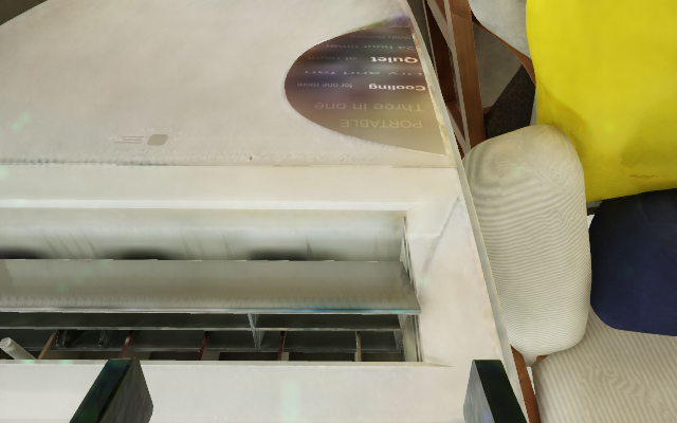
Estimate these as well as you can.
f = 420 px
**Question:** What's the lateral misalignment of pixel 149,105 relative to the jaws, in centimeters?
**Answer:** 13.8 centimeters to the left

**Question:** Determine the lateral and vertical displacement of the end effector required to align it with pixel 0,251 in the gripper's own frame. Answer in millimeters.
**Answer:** 220 millimeters to the left / 64 millimeters down

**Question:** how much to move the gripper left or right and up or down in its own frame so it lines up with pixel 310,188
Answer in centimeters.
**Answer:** 0.9 centimeters to the left / 1.9 centimeters down

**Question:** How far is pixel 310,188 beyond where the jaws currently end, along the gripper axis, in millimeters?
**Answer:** 153 millimeters

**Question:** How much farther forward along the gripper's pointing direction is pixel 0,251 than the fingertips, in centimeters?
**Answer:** 15.0 centimeters

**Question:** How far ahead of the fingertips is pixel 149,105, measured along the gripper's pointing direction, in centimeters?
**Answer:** 23.8 centimeters

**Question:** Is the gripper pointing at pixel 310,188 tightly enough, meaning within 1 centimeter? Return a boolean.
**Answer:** false

